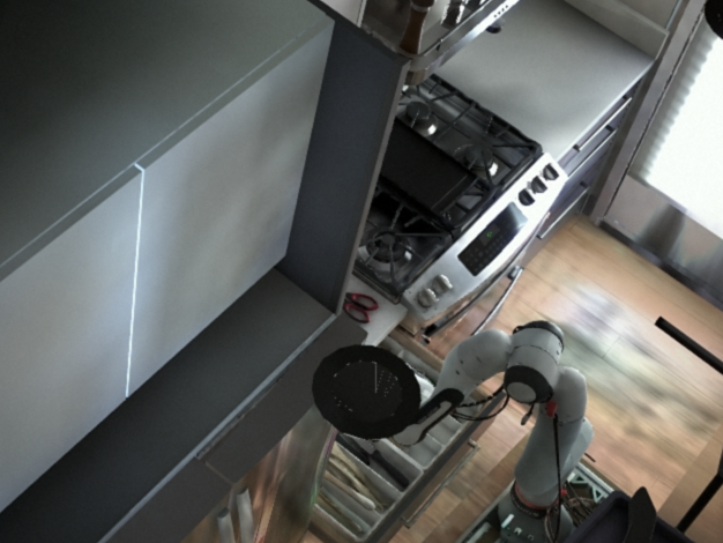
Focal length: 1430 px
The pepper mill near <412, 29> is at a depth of 3.41 m.
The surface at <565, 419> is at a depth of 3.37 m.
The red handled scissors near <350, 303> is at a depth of 4.01 m.
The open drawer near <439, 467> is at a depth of 3.81 m.
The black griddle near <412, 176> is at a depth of 4.25 m.
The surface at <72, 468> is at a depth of 2.65 m.
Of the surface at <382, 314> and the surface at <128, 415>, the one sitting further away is the surface at <382, 314>.
